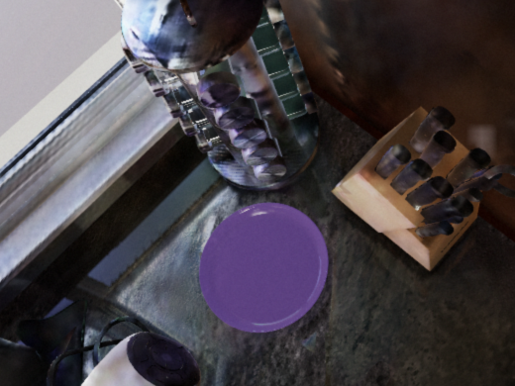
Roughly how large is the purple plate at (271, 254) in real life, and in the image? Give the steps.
Actual span ≈ 18.8 cm
Opposite edges: (216, 315), (311, 219)
Span in pixels = sqrt((311 - 216)^2 + (315 - 219)^2) = 135 px
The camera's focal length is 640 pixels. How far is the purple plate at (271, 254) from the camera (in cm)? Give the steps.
Depth = focal length * actual span / span in pixels = 640 * 18.8 / 135 = 89.1 cm
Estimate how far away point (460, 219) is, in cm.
67.6
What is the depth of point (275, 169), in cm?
90.0
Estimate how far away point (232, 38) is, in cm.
68.2
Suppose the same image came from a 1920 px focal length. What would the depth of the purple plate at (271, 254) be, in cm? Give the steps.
Depth = focal length * actual span / span in pixels = 1920 * 18.8 / 135 = 267.4 cm
